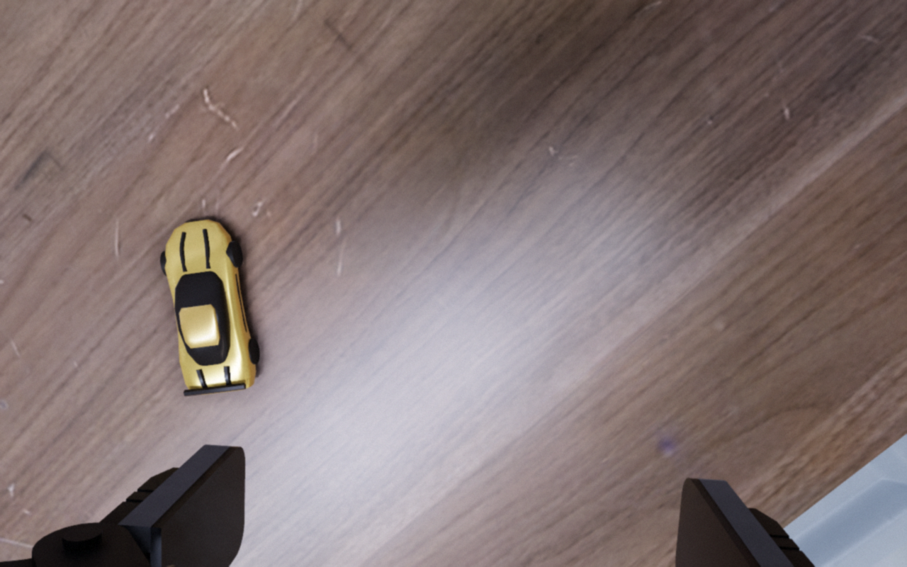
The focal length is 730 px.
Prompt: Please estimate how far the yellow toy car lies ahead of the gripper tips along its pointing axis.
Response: 153 millimetres

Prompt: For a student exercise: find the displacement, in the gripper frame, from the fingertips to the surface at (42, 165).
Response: 186 millimetres to the left, 71 millimetres up and 167 millimetres forward

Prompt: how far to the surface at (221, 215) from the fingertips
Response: 204 millimetres

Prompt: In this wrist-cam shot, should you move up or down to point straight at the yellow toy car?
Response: up

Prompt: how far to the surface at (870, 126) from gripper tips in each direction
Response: 155 millimetres to the right, 85 millimetres up and 160 millimetres forward

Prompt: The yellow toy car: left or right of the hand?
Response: left

